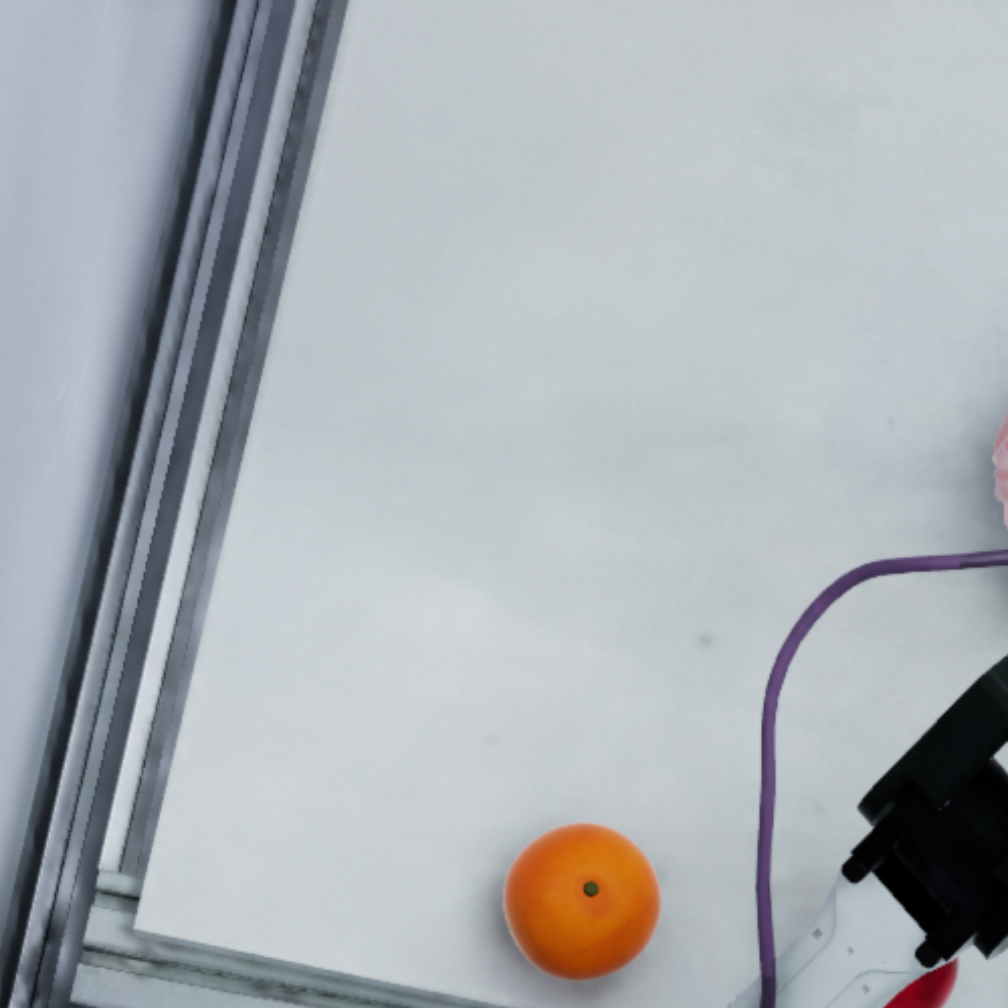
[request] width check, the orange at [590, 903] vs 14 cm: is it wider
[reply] Nope
